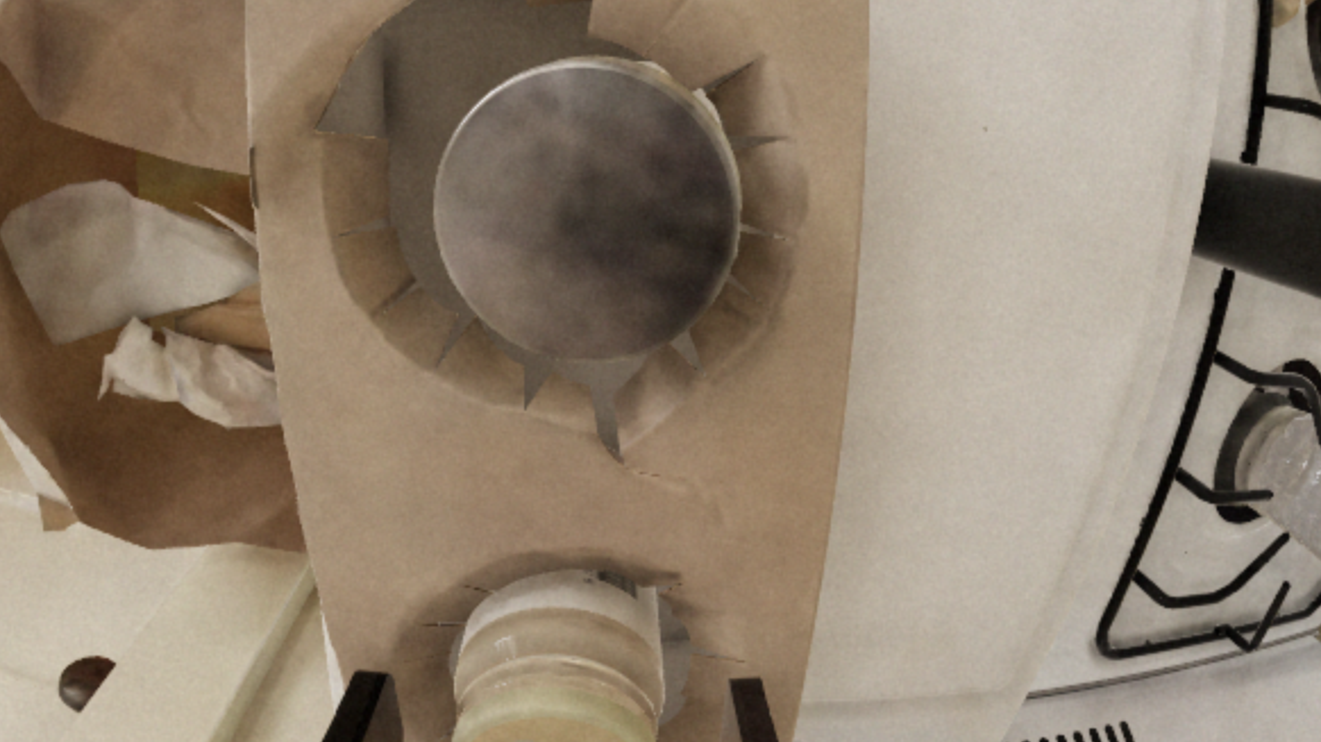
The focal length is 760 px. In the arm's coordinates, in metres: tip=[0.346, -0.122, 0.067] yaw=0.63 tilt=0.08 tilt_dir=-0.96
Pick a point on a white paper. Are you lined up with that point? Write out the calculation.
White paper: at (121, 253)
Spot straight below the gripper: (569, 555)
Gap right in the image: about -0.276 m
Gap up in the image: about 0.038 m
Image right, in the arm's axes = (cos(yaw), sin(yaw)) = (cos(0.63), sin(0.63)) = (0.808, 0.589)
Image up, in the arm's axes = (-sin(yaw), cos(yaw)) = (-0.589, 0.808)
Move = gap right * image right + gap up * image up = -0.276 * (0.808, 0.589) + 0.038 * (-0.589, 0.808) = (-0.245, -0.132) m
New position = tip + move = (0.346, -0.122) + (-0.245, -0.132) = (0.101, -0.254) m
Distance to move = sqrt((-0.245)^2 + (-0.132)^2) = 0.278 m
Lined up (within 0.02 m)? 0.278 >= 0.02, so no
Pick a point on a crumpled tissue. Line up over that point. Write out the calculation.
Crumpled tissue: at (205, 368)
Spot straight below the gripper: (569, 555)
Gap right in the image: about -0.244 m
Gap up in the image: about -0.045 m (measured parallel to the ground, though from here the point appears above the landing spot)
Image right, in the arm's axes = (cos(yaw), sin(yaw)) = (cos(0.63), sin(0.63)) = (0.808, 0.589)
Image up, in the arm's axes = (-sin(yaw), cos(yaw)) = (-0.589, 0.808)
Move = gap right * image right + gap up * image up = -0.244 * (0.808, 0.589) + (-0.045) * (-0.589, 0.808) = (-0.171, -0.180) m
New position = tip + move = (0.346, -0.122) + (-0.171, -0.180) = (0.175, -0.302) m
Distance to move = sqrt((-0.171)^2 + (-0.180)^2) = 0.248 m
Lined up before the move (within 0.02 m)? 0.248 >= 0.02, so no
